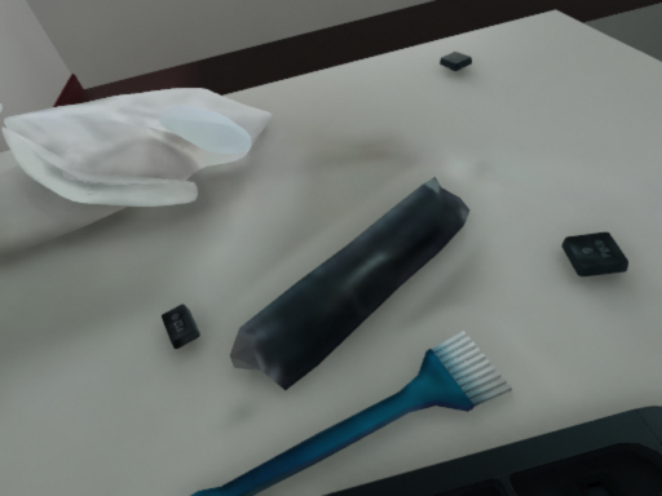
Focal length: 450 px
Does the camera see the blue cleaning brush at pixel (418, 393) from a shorter distance than the keycap at pixel (463, 61)? (Y/N) -> Y
Estimate how far the keycap at pixel (463, 61) lies from the white crumpled bag at pixel (188, 123) in the physical scene. -> about 17.7cm
Is the distance from the camera to the spot at (363, 437) smaller than the distance from the camera to the white crumpled bag at pixel (188, 123)? (Y/N) -> Y
The spot at (107, 187) — depth? -> about 20.5cm
camera to the spot at (316, 353) distance pls -> about 15.0cm
